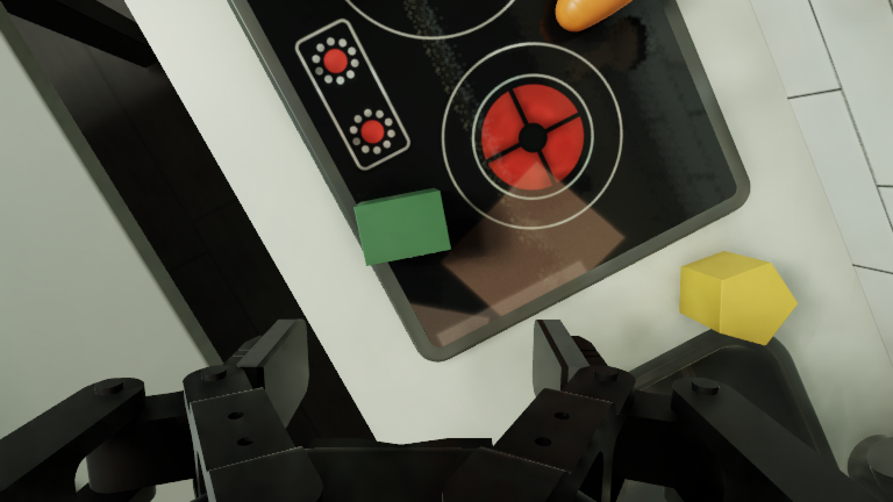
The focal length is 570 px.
- Measure the green block at x=409, y=237 to the yellow block at x=733, y=309, straight line. (in cm)
= 15.4
- Can you estimate how wide the green block at x=409, y=237 actually is in cm?
= 3.7
- What's the range from the camera to the yellow block at x=733, y=309 in cm?
= 26.3
